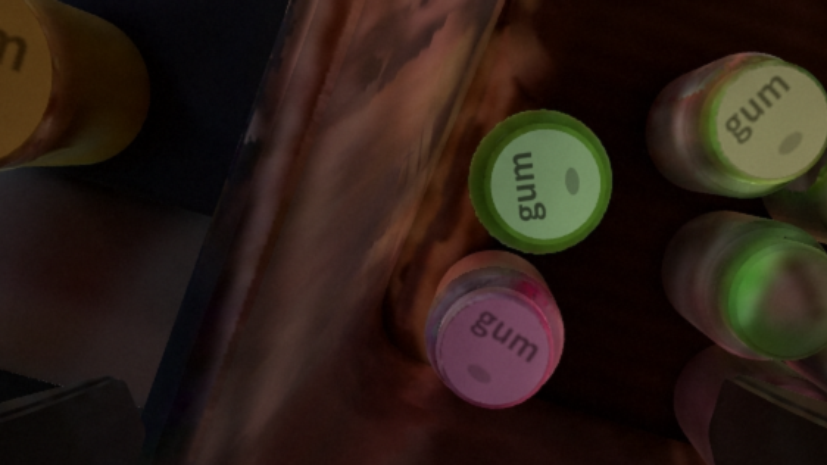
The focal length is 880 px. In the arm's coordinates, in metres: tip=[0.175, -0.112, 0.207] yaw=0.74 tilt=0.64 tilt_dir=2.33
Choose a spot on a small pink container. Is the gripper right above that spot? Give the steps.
Small pink container: pixel (453, 284)
Going straight down, the gripper lands at: (467, 235)
Error right in the image ≈ -0.003 m
Error up in the image ≈ -0.011 m
Image right, in the arm's axes = (cos(yaw), sin(yaw)) = (cos(0.74), sin(0.74)) = (0.738, 0.674)
Image up, in the arm's axes = (-sin(yaw), cos(yaw)) = (-0.674, 0.738)
Move = error right · image right + error up · image up = -0.003 · (0.738, 0.674) + (-0.011) · (-0.674, 0.738) = (0.005, -0.010) m
Target = tip + move = (0.175, -0.112) + (0.005, -0.010) = (0.180, -0.122) m
Length of the move = √(0.005² + (-0.010)²) = 0.011 m
Lined up (within 0.02 m)? 0.011 < 0.02, so yes
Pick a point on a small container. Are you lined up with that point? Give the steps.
Small container: pixel (683, 290)
Going straight down, the gripper lands at: (467, 235)
Error right in the image ≈ 0.079 m
Error up in the image ≈ -0.016 m
Image right, in the arm's axes = (cos(yaw), sin(yaw)) = (cos(0.74), sin(0.74)) = (0.738, 0.674)
Image up, in the arm's axes = (-sin(yaw), cos(yaw)) = (-0.674, 0.738)
Move = error right · image right + error up · image up = 0.079 · (0.738, 0.674) + (-0.016) · (-0.674, 0.738) = (0.069, 0.041) m
Target = tip + move = (0.175, -0.112) + (0.069, 0.041) = (0.244, -0.071) m
Length of the move = √(0.069² + 0.041²) = 0.080 m
Lined up (within 0.02 m)? 0.080 ≥ 0.02, so no
